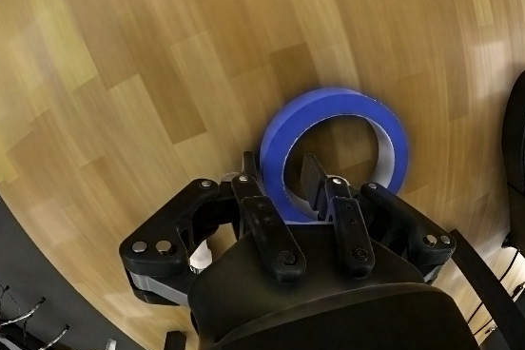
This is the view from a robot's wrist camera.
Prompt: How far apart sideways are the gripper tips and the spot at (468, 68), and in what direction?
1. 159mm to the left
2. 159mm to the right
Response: 2

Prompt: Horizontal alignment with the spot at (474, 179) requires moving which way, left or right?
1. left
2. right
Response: 2

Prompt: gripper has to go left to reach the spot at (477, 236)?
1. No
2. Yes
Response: 1

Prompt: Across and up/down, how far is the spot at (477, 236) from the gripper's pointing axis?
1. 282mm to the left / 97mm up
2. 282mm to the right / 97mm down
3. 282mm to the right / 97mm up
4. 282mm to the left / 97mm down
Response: 2

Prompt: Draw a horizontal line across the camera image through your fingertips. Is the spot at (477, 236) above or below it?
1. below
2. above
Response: 1

